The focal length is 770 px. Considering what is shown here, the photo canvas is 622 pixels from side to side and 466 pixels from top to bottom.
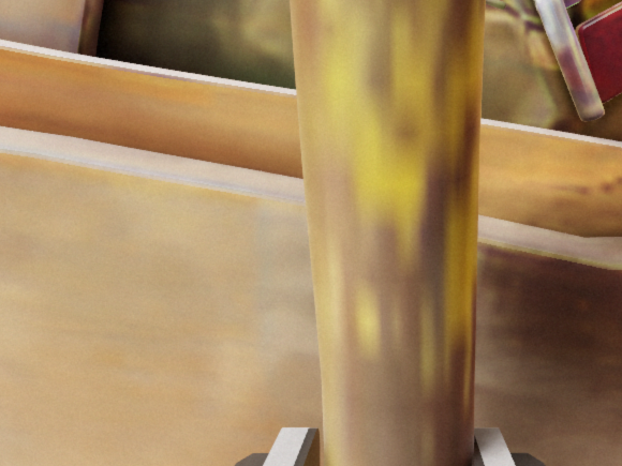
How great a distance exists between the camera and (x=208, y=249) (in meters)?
0.175

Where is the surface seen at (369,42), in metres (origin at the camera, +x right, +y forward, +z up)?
(0.008, 0.101, 0.025)

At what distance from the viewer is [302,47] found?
4.26 inches

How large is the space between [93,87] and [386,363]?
0.119 m

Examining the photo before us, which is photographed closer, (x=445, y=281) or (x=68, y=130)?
(x=445, y=281)

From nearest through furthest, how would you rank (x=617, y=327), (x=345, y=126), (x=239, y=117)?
1. (x=345, y=126)
2. (x=617, y=327)
3. (x=239, y=117)

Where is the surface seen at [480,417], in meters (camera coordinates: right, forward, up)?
(0.040, 0.180, -0.043)

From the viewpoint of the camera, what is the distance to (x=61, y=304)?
0.184 m

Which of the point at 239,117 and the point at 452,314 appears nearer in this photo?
the point at 452,314

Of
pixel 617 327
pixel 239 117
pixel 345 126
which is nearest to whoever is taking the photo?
pixel 345 126

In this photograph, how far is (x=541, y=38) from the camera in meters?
0.215

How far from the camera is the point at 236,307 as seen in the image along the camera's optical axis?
7.02 inches

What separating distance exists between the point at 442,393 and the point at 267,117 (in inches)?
3.85

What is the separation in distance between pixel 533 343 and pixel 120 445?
0.101 metres

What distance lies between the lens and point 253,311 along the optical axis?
178 mm

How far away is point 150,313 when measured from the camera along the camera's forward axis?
0.595ft

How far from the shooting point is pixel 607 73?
0.677ft

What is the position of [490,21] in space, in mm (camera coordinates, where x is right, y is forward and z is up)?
(51, 215, 60)

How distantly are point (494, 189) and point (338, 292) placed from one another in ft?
0.286

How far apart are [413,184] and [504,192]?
0.295 ft

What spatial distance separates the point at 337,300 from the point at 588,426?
0.094 m

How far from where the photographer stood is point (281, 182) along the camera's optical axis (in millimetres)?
183

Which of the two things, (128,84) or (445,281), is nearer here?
(445,281)
